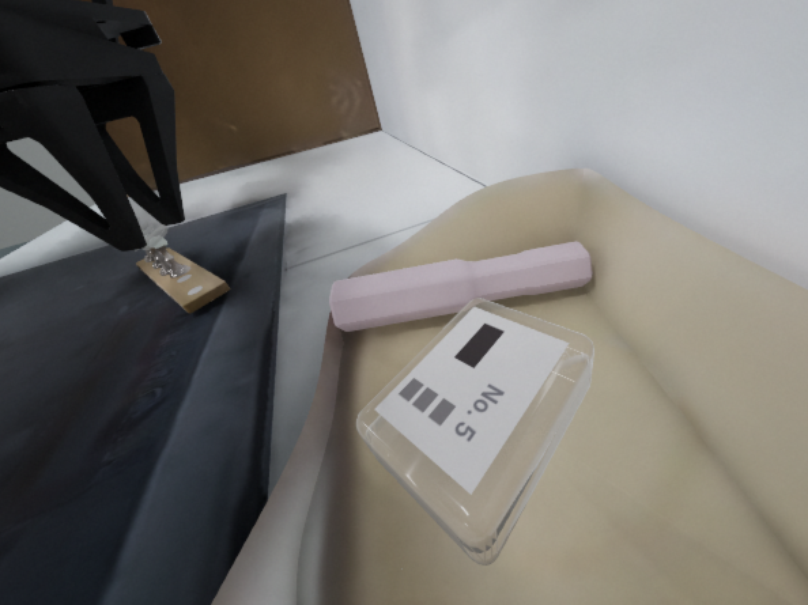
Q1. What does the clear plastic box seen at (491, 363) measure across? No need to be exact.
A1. about 2 inches

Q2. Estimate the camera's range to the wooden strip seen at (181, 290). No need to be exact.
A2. about 7 inches

